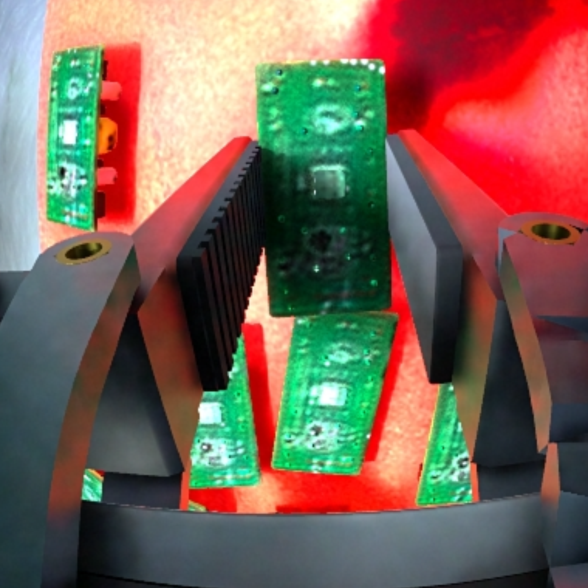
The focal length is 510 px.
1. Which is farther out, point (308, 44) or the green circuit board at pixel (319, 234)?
Point (308, 44) is the farther one.
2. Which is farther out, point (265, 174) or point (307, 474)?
Point (307, 474) is the farther one.
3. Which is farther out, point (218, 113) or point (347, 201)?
Point (218, 113) is the farther one.
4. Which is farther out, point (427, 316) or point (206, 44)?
Point (206, 44) is the farther one.
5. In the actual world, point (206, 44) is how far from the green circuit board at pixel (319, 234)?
Roughly 7.5 centimetres in a straight line.
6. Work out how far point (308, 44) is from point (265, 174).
I get 5.2 centimetres.
